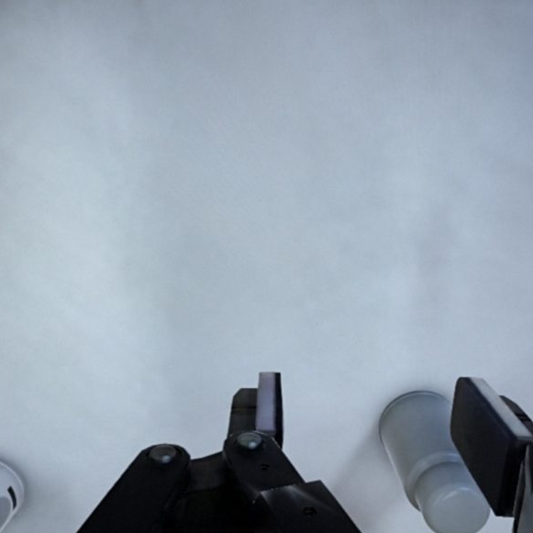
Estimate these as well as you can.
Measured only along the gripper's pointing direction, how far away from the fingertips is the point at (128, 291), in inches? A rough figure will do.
5 in
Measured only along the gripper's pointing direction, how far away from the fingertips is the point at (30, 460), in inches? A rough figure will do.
5 in
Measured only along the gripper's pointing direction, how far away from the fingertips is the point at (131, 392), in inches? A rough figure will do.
5 in
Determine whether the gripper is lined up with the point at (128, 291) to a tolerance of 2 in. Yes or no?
no
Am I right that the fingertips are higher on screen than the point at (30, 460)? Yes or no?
yes
